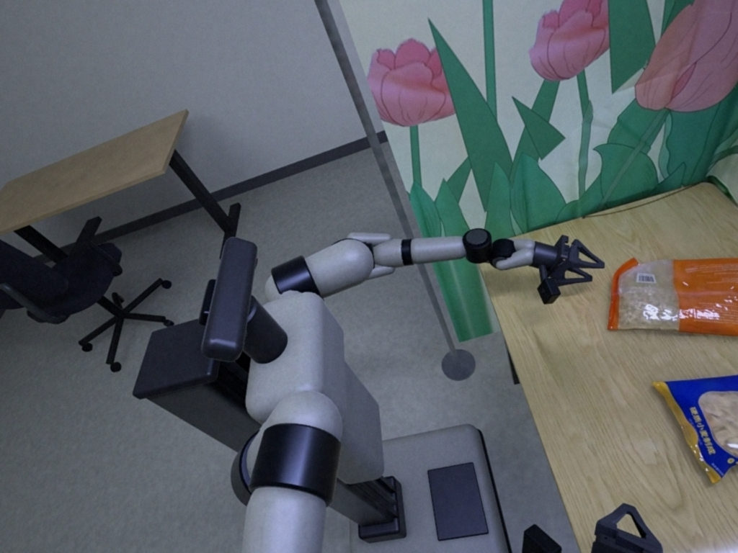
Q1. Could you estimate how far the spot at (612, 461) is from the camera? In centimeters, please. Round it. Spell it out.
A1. seventy-eight centimetres

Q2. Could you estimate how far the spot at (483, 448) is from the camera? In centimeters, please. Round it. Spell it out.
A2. one hundred forty-seven centimetres

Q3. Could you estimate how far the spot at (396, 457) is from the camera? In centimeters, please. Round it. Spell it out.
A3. one hundred forty-six centimetres

